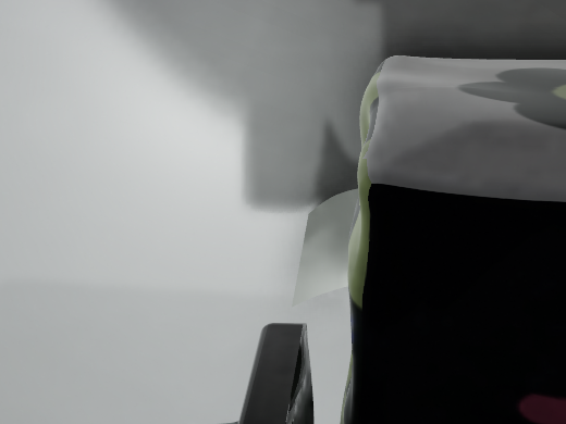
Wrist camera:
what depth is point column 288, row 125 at 21.3 centimeters.
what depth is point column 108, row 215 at 22.3 centimeters.
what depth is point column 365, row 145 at 14.6 centimeters.
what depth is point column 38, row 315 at 23.2 centimeters.
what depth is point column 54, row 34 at 21.1 centimeters.
